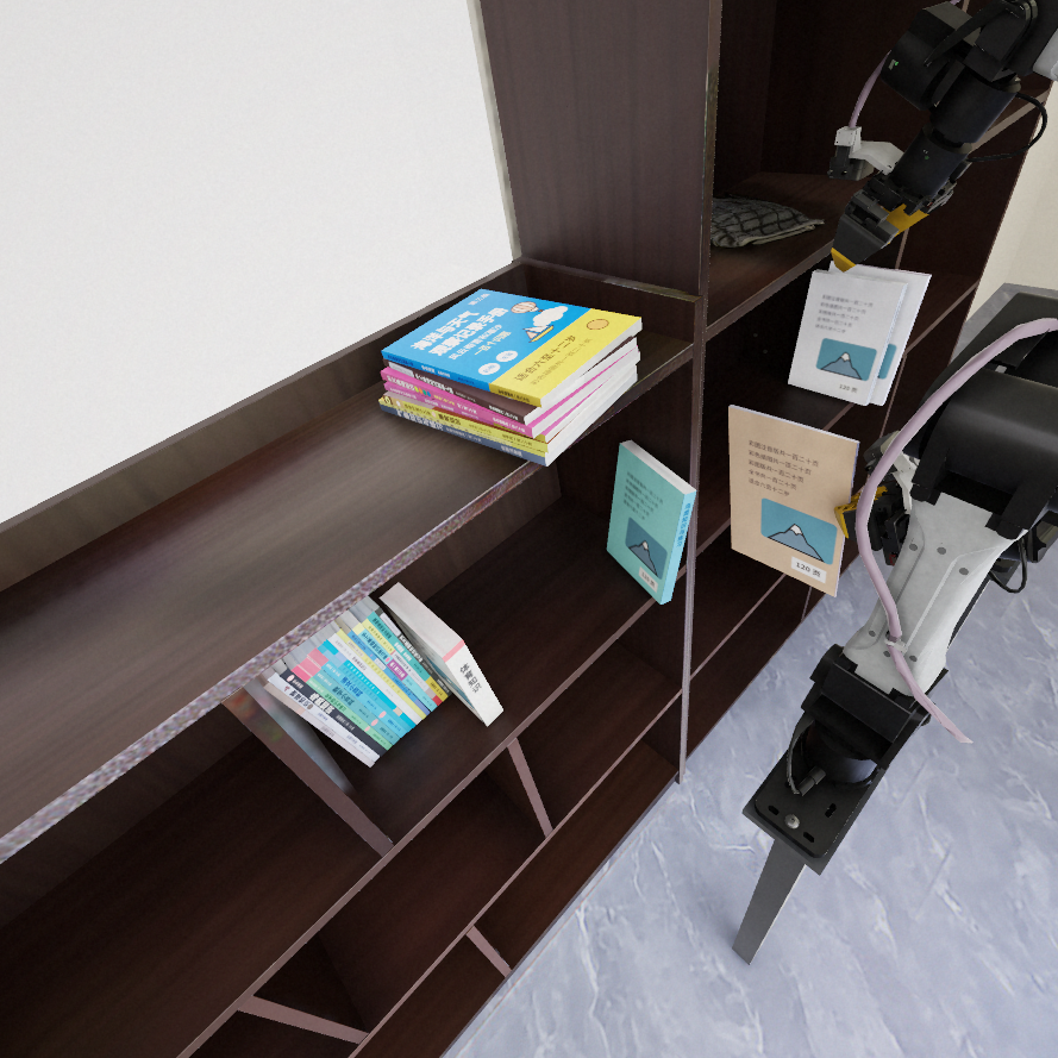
width (the white book at (x=858, y=324)) (millimeters)	163
